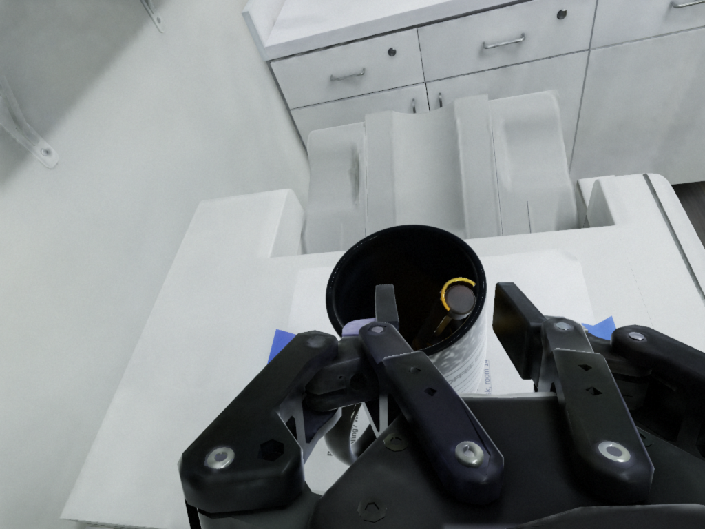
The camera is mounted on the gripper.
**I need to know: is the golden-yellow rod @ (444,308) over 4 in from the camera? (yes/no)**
yes

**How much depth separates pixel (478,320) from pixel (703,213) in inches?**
49.8 in

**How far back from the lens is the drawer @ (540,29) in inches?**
44.1 in

